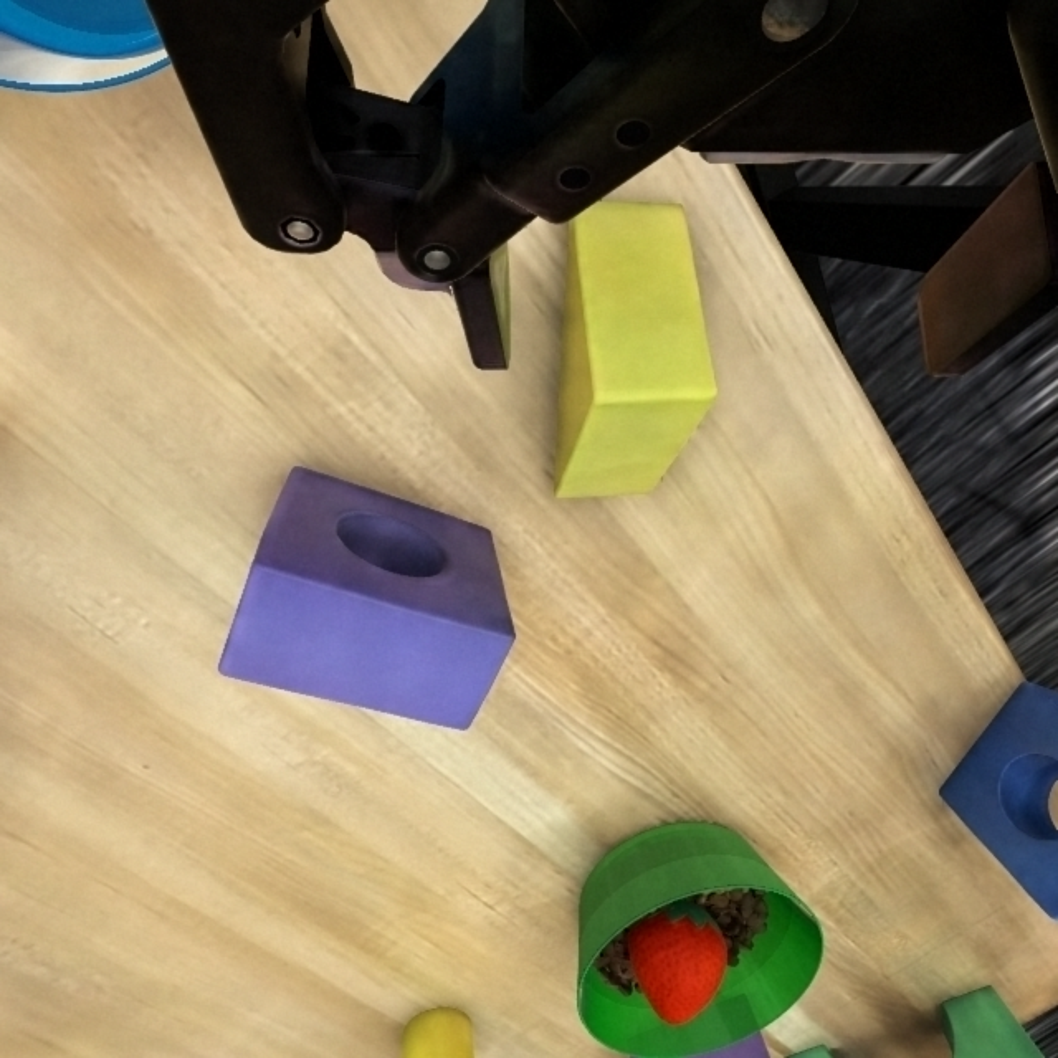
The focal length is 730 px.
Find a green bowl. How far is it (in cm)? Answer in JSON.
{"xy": [733, 1019], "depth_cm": 36.9}
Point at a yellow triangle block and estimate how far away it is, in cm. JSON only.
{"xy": [635, 305], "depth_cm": 22.1}
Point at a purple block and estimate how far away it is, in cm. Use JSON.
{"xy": [389, 567], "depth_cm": 25.5}
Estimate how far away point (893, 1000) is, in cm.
46.2
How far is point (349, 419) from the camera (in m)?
0.253
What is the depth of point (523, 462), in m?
0.270
